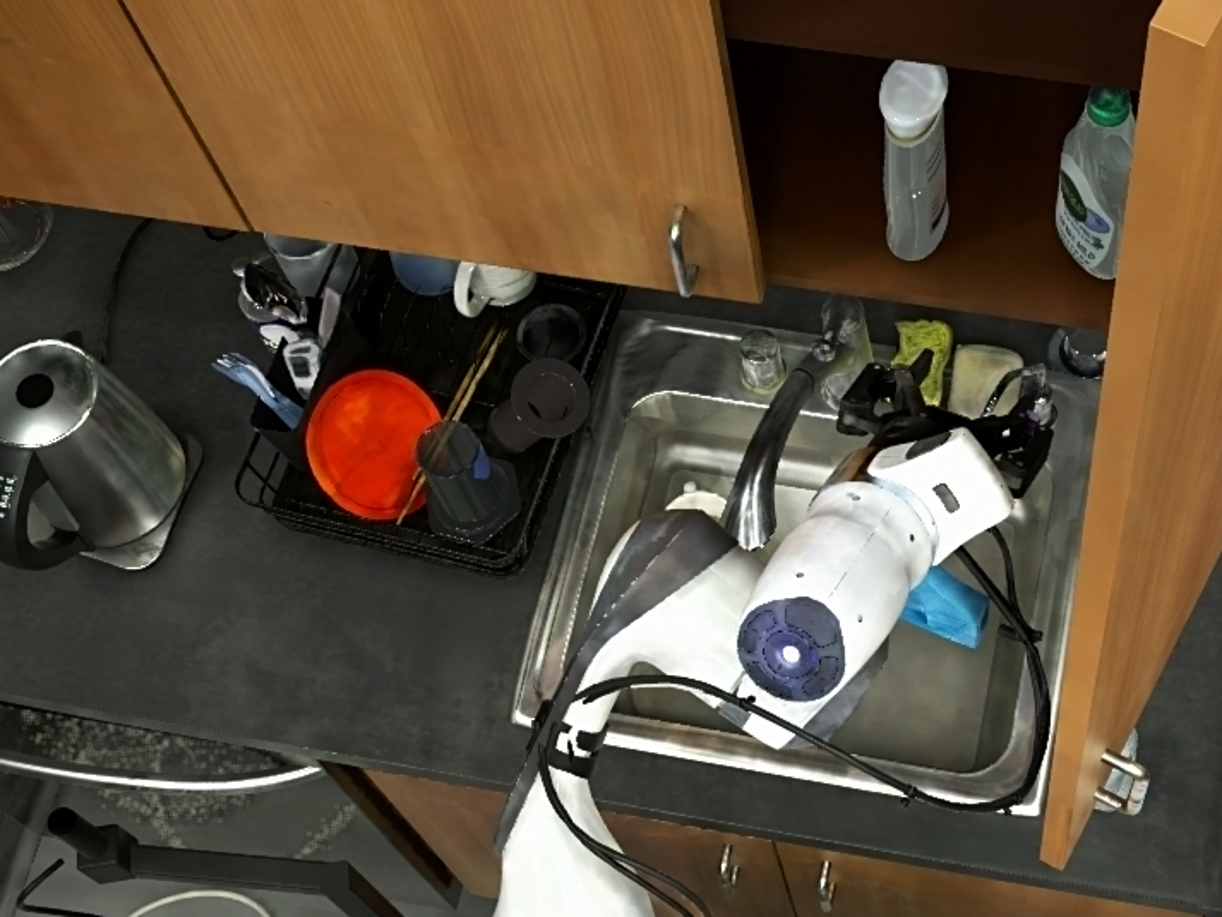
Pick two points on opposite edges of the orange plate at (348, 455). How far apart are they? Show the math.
True span ≈ 15.4 cm
Edge pixels: (337, 503), (401, 375)
Span in pixels = √((401 − 337)² + (503 − 375)²) = 143 px
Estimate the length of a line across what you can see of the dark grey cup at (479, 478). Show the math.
True span ≈ 9.7 cm
Edge pixels: (423, 490), (514, 471)
Span in pixels = √((514 − 423)² + (490 − 471)²) = 93 px
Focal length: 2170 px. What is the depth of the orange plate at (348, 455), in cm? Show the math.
Depth = focal length × true span ÷ span in pixels = 2170 × 15.4 ÷ 143 = 233.7 cm
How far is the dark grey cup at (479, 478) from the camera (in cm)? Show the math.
Depth = focal length × true span ÷ span in pixels = 2170 × 9.7 ÷ 93 = 226.3 cm
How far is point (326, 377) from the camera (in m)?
2.238
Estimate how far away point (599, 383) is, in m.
2.377
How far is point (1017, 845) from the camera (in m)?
2.133
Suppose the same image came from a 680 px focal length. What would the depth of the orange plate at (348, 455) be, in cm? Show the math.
Depth = focal length × true span ÷ span in pixels = 680 × 15.4 ÷ 143 = 73.2 cm
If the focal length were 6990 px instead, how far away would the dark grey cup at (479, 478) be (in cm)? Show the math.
Depth = focal length × true span ÷ span in pixels = 6990 × 9.7 ÷ 93 = 729.1 cm
